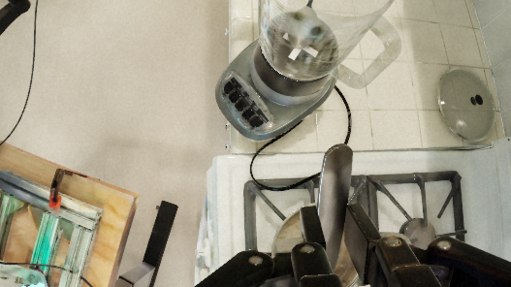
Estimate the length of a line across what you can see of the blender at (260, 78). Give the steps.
Actual size ≈ 14.9 cm
Edge pixels: (237, 55), (301, 120)
Size in pixels = √((301 - 237)² + (120 - 55)²) = 91 px
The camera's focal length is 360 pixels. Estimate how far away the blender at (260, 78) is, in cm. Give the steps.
Depth = focal length · actual size / size in pixels = 360 · 14.9 / 91 = 58.9 cm
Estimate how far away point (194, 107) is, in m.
1.578
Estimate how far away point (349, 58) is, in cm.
70.3
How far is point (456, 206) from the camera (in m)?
0.677
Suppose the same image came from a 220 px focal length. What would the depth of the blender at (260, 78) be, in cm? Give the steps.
Depth = focal length · actual size / size in pixels = 220 · 14.9 / 91 = 36.0 cm
